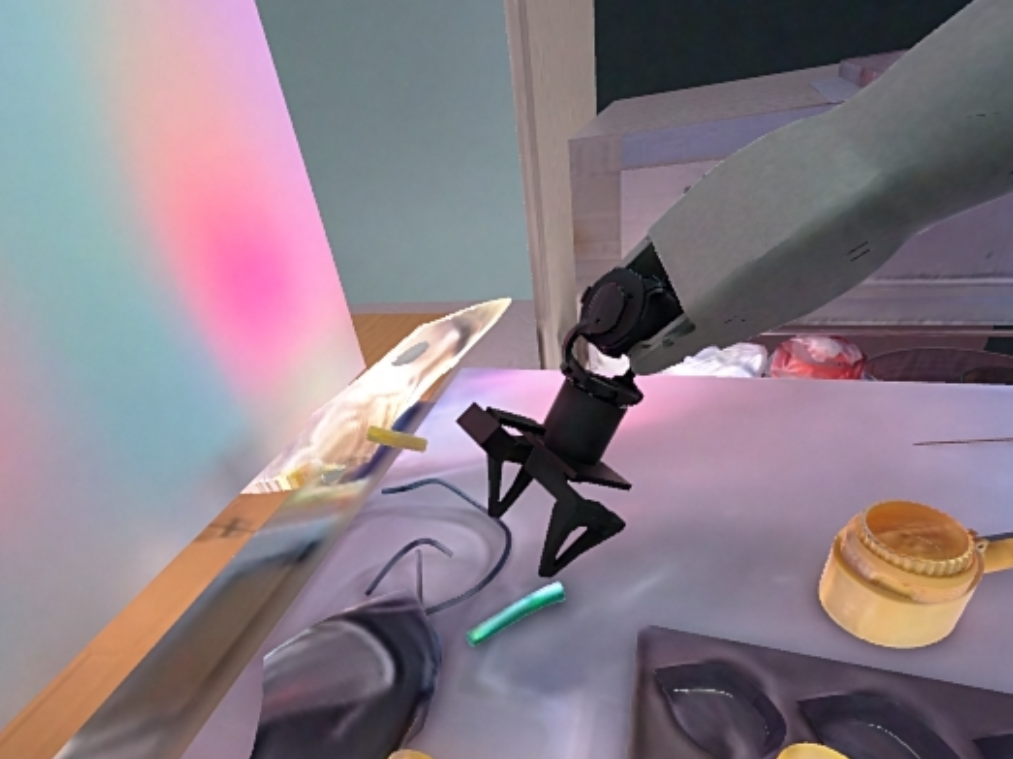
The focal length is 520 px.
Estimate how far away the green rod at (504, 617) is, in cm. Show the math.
Actual size ≈ 10.5 cm
Edge pixels: (466, 638), (563, 588)
Size in pixels = sqrt((563 - 466)^2 + (638 - 588)^2) = 109 px
Depth = focal length * actual size / size in pixels = 520 * 10.5 / 109 = 50.1 cm
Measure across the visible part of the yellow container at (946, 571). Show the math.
Actual size ≈ 10.0 cm
Edge pixels: (937, 640), (954, 519)
Size in pixels = sqrt((954 - 937)^2 + (640 - 519)^2) = 122 px
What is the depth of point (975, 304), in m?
1.140
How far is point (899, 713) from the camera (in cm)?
36.5
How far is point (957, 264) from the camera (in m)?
1.106
